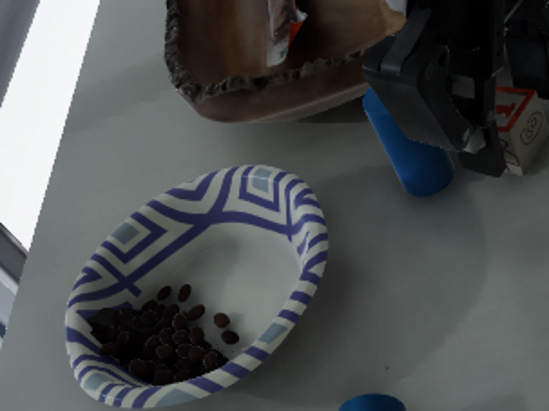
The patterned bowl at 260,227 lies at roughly 487 mm from the camera.
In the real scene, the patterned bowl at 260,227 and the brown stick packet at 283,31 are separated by 149 mm, point to point.
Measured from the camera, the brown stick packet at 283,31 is 571 mm away.
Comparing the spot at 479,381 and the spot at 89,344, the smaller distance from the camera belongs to the spot at 479,381.
